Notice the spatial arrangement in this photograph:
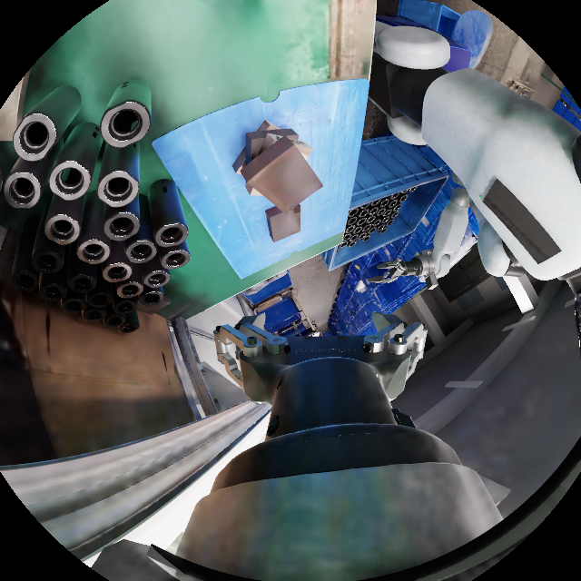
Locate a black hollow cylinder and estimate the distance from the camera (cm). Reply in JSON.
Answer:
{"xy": [129, 101], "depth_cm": 11.5}

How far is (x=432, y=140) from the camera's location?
32.3 cm

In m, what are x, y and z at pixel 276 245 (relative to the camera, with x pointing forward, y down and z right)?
(0.622, -0.120, -0.038)

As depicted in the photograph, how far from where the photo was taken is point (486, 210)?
290 mm

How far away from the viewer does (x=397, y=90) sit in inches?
12.29

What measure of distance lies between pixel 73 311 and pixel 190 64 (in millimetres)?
401

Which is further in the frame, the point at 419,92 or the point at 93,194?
the point at 419,92

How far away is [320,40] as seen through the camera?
7.47 inches

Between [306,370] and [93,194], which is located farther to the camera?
[93,194]

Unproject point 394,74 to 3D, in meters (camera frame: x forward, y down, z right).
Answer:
(0.292, -0.423, 0.204)

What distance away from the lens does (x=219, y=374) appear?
2.222ft

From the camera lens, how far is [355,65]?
0.242 metres

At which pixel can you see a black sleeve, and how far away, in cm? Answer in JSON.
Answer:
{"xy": [168, 204], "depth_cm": 27.4}

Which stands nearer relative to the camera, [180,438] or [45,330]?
[180,438]

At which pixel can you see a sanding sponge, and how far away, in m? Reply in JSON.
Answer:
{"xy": [280, 172], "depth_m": 0.280}

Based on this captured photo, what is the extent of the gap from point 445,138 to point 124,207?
490mm

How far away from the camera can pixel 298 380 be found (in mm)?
81

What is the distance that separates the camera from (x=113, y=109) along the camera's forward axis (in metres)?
0.112

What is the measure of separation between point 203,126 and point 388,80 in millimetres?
371

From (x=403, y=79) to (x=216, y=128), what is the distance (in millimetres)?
359
